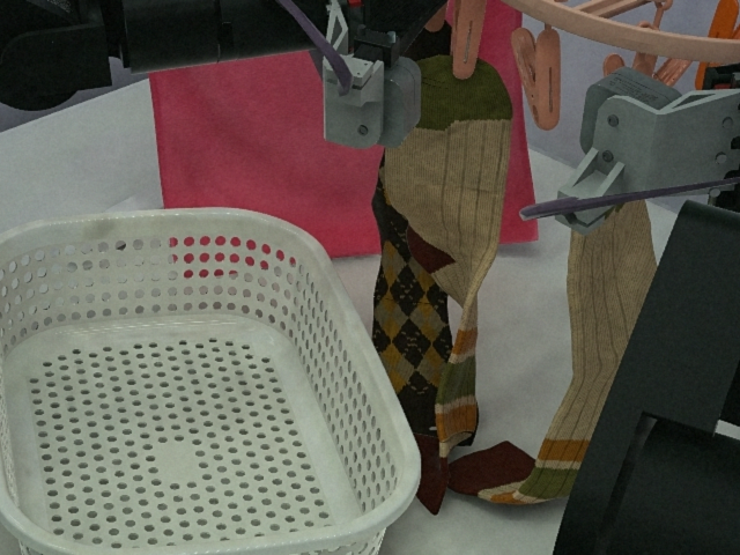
Prompt: How far into the scene is the white perforated basket at [353, 535], counting from the camera? Reply in plain English.
Response: From where the picture was taken, the white perforated basket at [353, 535] is about 87.4 cm away.

Prompt: What's the distance from my viewpoint to the beige ribbed sock at [454, 147]? Reply in plain English.
Response: The depth of the beige ribbed sock at [454, 147] is 99.2 cm.

Prompt: depth of point [422, 6]
Reply in plain English.
Response: Seen from the camera, point [422, 6] lies at a depth of 95.2 cm.

Prompt: Is point [643, 342] more than 30 cm from where the picture was taken?
Response: Yep

Prompt: How far does point [497, 260] lie from the point of view of this shot? Reply in plain English.
Response: Point [497, 260] has a depth from the camera of 129.9 cm.

Prompt: Report the depth value at point [394, 231]. Reply in plain English.
Response: Looking through the camera, point [394, 231] is about 111.0 cm away.

Prompt: What's the camera depth reading for point [397, 200]? Reply in plain English.
Response: Looking through the camera, point [397, 200] is about 102.4 cm away.

